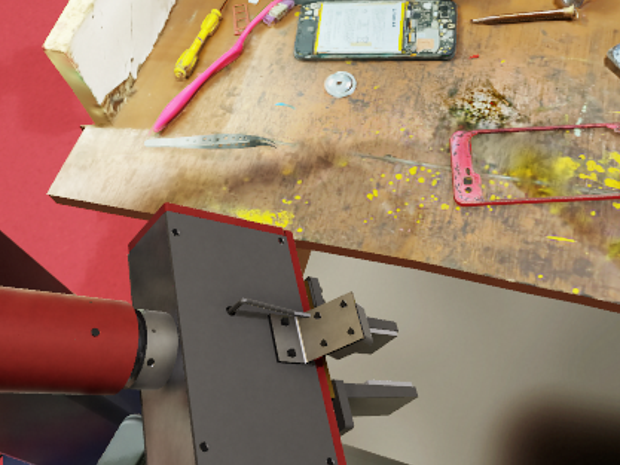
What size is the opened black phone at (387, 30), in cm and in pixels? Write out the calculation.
Real span ≈ 15.7 cm
Opposite edges: (296, 30), (456, 30)
Apparent span = 456 - 296 = 160 px
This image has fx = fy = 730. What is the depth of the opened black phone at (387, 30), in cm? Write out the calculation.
Depth = focal length * real span / apparent span = 730 * 15.7 / 160 = 71.6 cm
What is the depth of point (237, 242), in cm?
39.8
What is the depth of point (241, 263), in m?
0.391
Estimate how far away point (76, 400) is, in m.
0.910
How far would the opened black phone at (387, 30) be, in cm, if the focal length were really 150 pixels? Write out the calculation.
Depth = focal length * real span / apparent span = 150 * 15.7 / 160 = 14.7 cm
